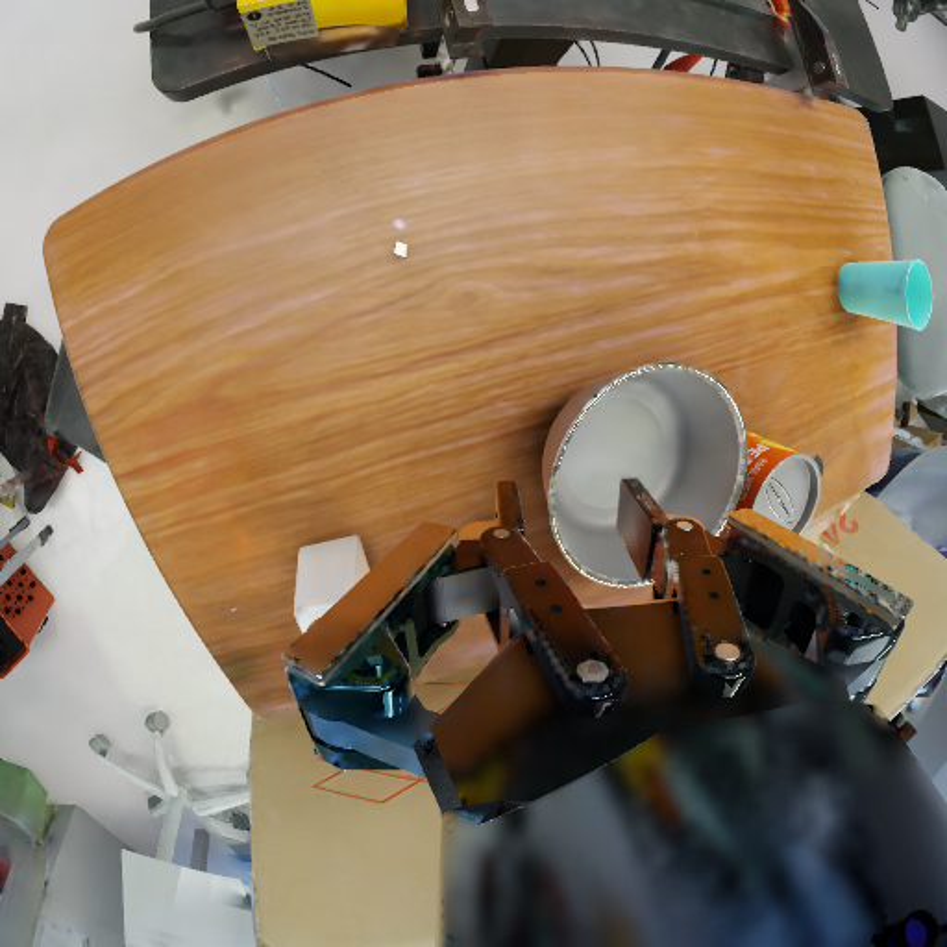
Does the teal cup sit on the left-hand side of the gripper in this picture?
Options: No | Yes
Answer:
No
Calculate the gripper-frame translation, excluding approach, that aligns the gripper with the point at x=936, y=583.
Options: right by 0.358 metres, up by 0.108 metres | left by 0.358 metres, up by 0.108 metres | left by 0.358 metres, down by 0.108 metres | right by 0.358 metres, down by 0.108 metres
Answer:
right by 0.358 metres, down by 0.108 metres
How far do the arm's fingertips sit from the point at x=326, y=202?
Options: 0.089 metres | 0.173 metres
Answer:
0.173 metres
What's the lateral misalignment of the point at x=491, y=102 relative to the jaws?
Options: right by 0.027 metres | left by 0.027 metres
Answer:
left by 0.027 metres
how much further does the gripper need to advance to be level with the teal cup
Options: 0.118 metres | 0.233 metres
Answer:
0.118 metres
